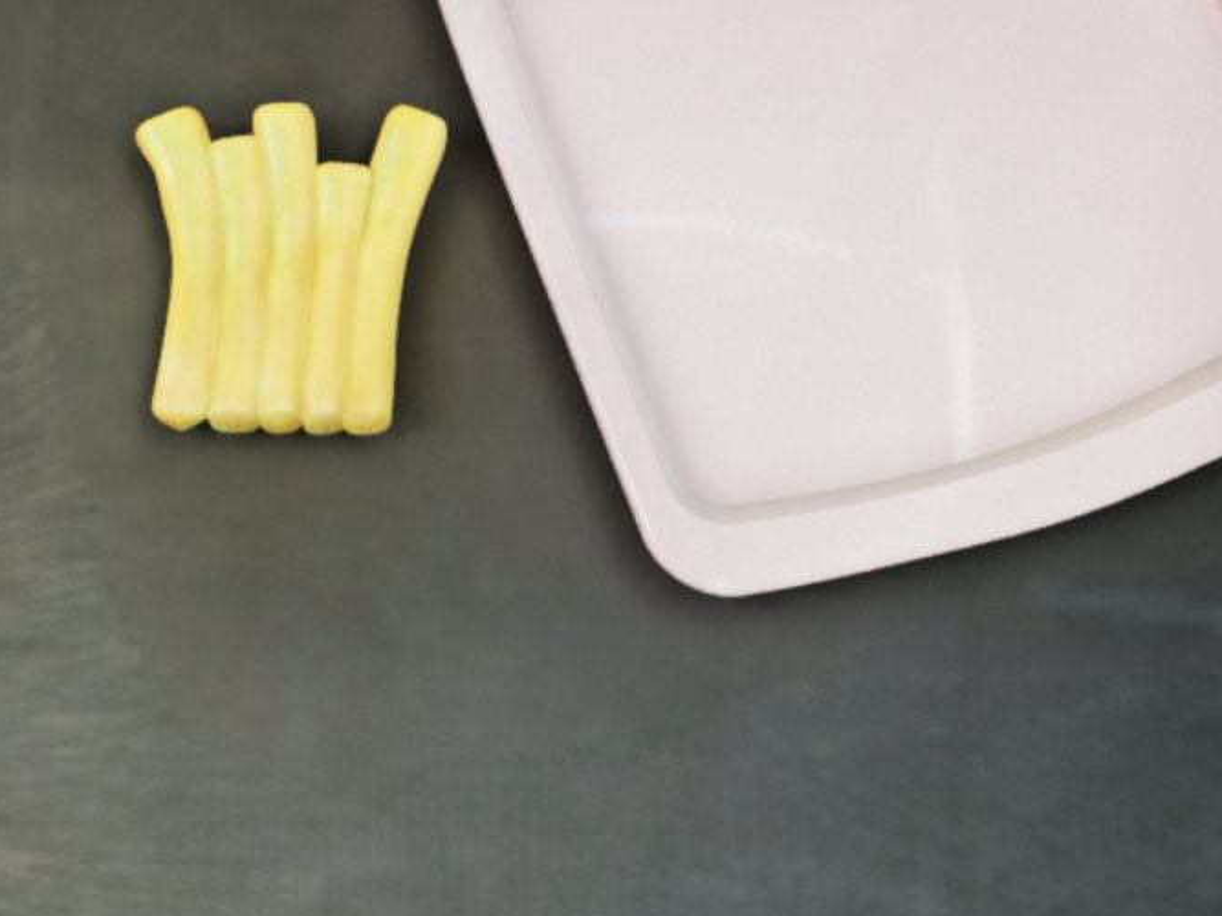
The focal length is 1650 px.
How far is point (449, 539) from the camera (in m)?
0.30
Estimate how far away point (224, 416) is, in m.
0.29
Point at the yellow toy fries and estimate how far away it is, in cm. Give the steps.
Location: (251, 308)
Edges: (291, 102), (291, 431)
Size in the image = 431 - 102 = 329 px
True size ≈ 5.9 cm
Distance = focal length * true size / size in the image = 1650 * 5.9 / 329 = 29.6 cm
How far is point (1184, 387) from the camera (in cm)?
29.4
